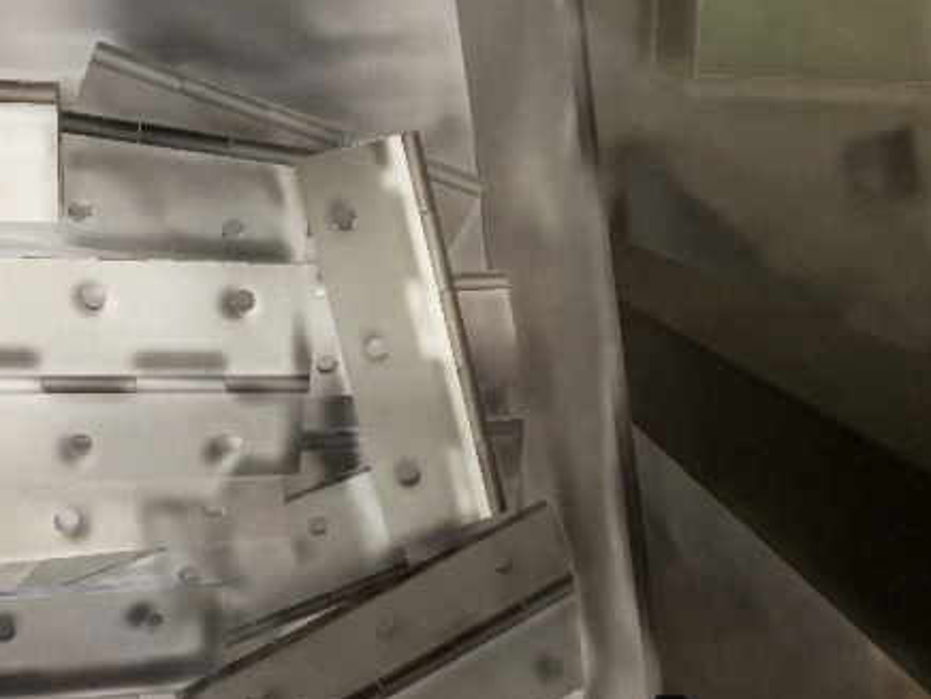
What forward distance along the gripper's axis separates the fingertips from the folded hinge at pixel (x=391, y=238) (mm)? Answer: 94mm.
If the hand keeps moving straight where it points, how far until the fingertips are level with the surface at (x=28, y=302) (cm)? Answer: 7.8cm.
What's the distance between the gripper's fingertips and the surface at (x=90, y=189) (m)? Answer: 0.114m.
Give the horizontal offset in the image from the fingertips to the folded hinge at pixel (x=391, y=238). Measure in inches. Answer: 0.7in left.
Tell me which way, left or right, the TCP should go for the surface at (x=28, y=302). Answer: Left.
